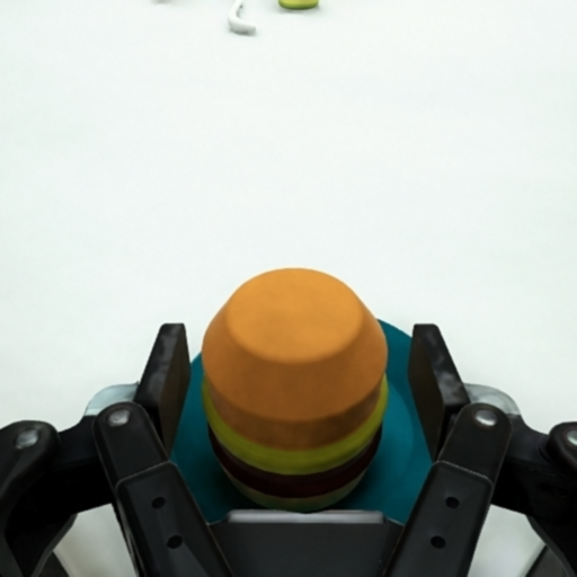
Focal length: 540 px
How far do you reckon the toy burger near [316, 416] is from the white curved rod near [240, 25] (inches)?
Answer: 19.3in
How far do you reckon pixel [94, 513] is from pixel [553, 144] (inches)?
Answer: 13.1in
How far do you reckon pixel [144, 253] is from pixel [342, 284] (inches)?
Answer: 5.7in
How far do you reckon pixel [549, 414] is from pixel [38, 461] (inches)?
Answer: 6.4in
